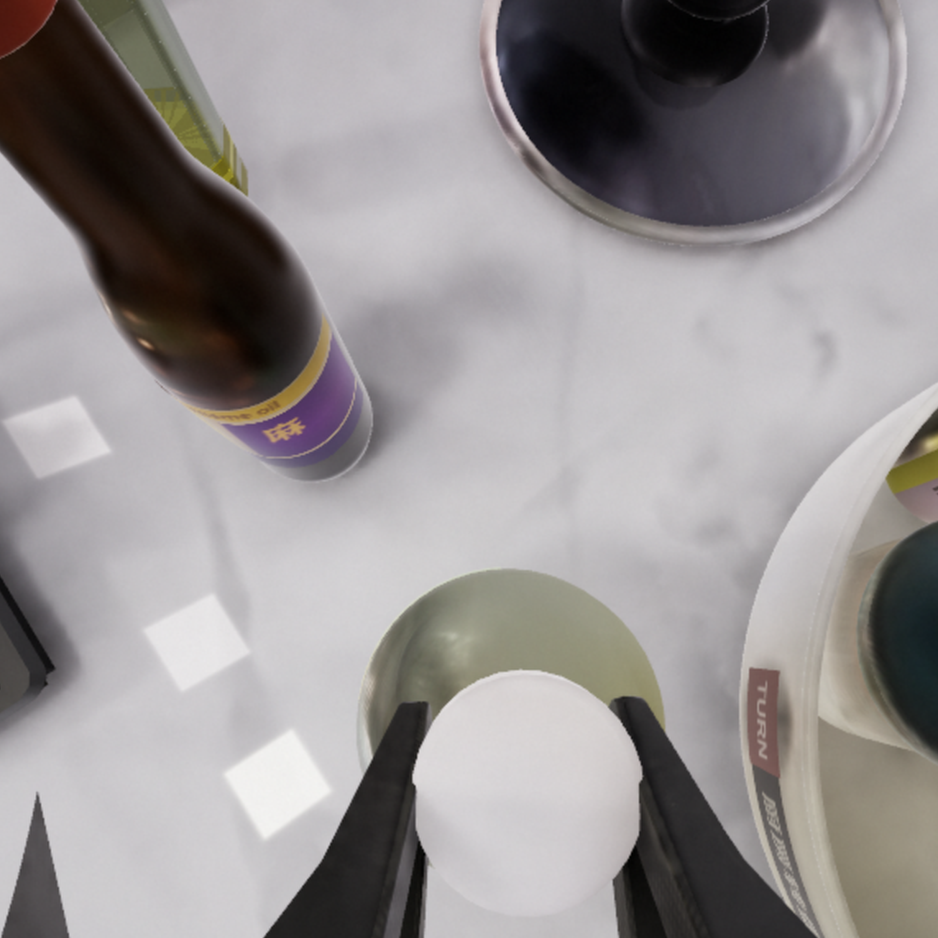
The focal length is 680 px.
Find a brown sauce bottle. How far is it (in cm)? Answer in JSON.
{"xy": [230, 332], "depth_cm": 16.6}
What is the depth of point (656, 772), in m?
0.092
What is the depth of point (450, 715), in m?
0.091
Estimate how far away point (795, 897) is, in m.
0.227
